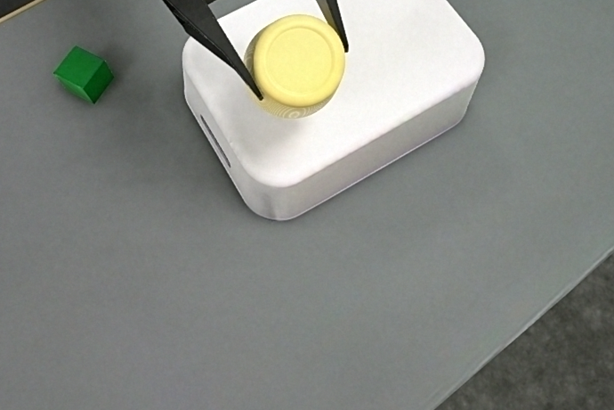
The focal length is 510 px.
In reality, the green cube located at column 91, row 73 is 5 centimeters wide.
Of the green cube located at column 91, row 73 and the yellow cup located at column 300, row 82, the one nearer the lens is the yellow cup.
